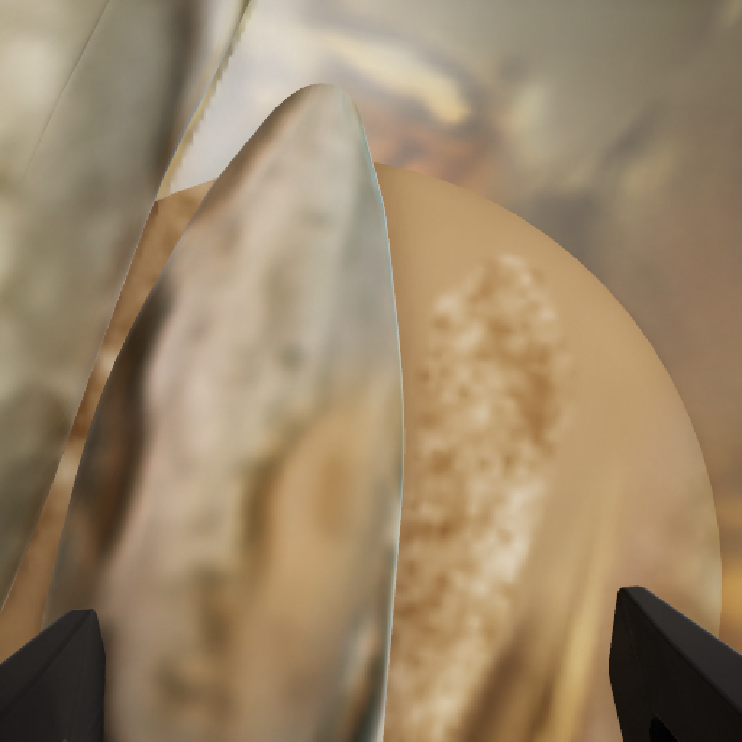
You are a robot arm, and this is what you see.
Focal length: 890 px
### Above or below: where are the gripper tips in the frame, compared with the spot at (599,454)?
Below.

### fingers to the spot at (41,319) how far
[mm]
Approximately 55 mm.

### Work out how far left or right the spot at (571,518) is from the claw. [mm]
Right: 31 mm.

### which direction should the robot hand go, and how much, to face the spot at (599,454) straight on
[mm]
Right: 35 mm; up: 9 mm.

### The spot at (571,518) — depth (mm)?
Approximately 127 mm.

